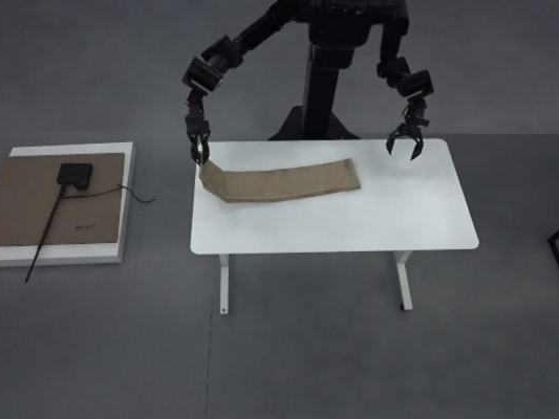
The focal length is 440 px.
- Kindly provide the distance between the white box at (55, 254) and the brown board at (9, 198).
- 1.7 ft
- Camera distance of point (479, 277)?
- 8.6 ft
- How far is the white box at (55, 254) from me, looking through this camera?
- 8.1 ft
